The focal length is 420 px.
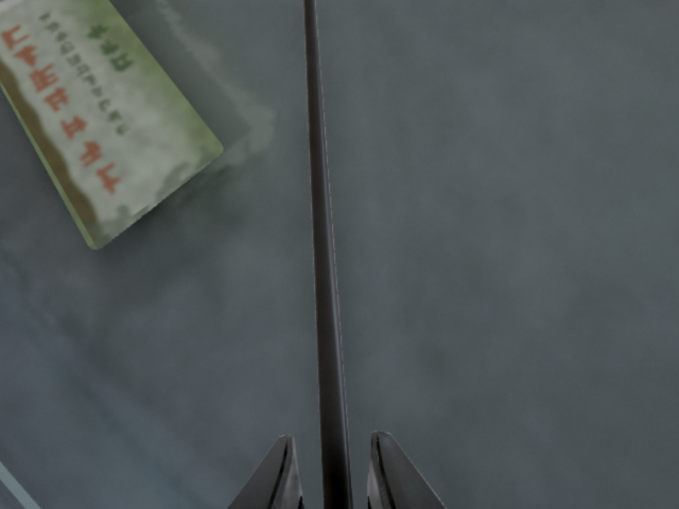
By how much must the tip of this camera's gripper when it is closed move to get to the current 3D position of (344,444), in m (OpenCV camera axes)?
(0.003, 0.000, 0.008)

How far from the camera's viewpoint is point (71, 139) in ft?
0.455

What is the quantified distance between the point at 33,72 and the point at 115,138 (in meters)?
0.047

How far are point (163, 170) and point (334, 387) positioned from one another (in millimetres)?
87

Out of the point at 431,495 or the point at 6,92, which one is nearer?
the point at 431,495

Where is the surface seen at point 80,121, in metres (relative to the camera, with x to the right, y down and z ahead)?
(-0.090, -0.046, 0.141)

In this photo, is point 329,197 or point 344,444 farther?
point 329,197

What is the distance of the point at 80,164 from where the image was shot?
13.5 centimetres

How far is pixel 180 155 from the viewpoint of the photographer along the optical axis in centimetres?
13.6

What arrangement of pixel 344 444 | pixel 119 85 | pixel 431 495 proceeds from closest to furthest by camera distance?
1. pixel 431 495
2. pixel 344 444
3. pixel 119 85

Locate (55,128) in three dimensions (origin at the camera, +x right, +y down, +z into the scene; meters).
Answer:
(-0.098, -0.043, 0.140)

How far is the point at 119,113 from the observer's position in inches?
5.59

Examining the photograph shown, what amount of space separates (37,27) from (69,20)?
0.012m

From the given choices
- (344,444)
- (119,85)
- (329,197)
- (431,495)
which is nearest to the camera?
(431,495)

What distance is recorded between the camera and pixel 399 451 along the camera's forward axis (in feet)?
0.274

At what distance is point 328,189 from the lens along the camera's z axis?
12.7cm

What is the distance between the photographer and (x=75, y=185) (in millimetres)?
132

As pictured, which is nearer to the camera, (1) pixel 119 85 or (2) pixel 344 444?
(2) pixel 344 444

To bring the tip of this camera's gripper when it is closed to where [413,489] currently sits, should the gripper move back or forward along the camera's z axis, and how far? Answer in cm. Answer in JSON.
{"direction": "back", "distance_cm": 2.4}

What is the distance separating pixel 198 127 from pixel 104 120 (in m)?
0.034

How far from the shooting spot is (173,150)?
5.39 inches

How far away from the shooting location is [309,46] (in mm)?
146

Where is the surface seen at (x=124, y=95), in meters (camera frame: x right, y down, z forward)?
(-0.076, -0.056, 0.145)

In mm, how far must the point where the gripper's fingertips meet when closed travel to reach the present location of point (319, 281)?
44
